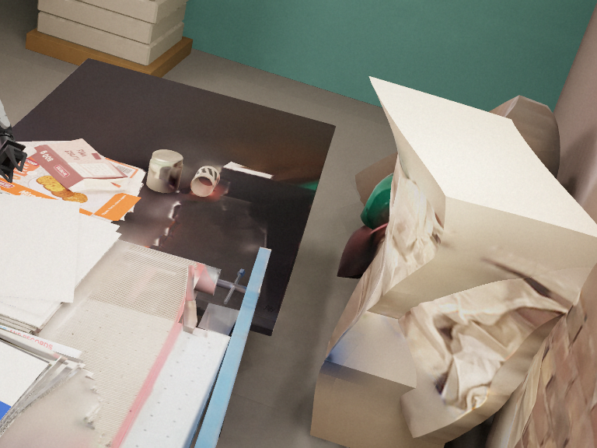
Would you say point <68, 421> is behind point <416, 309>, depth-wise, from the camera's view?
No
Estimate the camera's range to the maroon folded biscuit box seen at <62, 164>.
3.10 m
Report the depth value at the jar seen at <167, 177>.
3.36 m
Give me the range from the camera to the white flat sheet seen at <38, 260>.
2.50 m
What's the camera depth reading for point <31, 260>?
2.49 m
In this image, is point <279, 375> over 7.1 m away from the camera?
No
